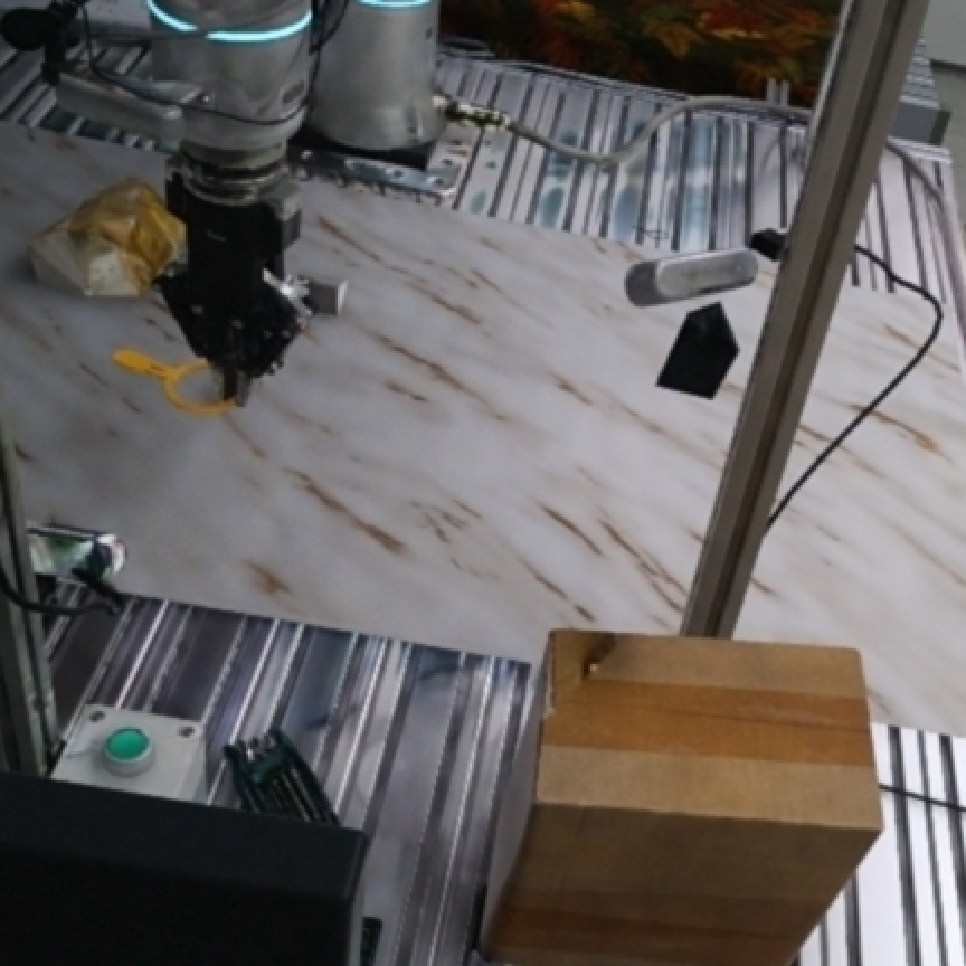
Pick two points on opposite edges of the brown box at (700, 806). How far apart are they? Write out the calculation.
Actual size ≈ 22.1 cm
Edges: (505, 794), (883, 819)
Apparent size = √((883 − 505)² + (819 − 794)²) = 379 px
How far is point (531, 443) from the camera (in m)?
1.21
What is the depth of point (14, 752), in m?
0.81
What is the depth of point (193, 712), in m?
0.94
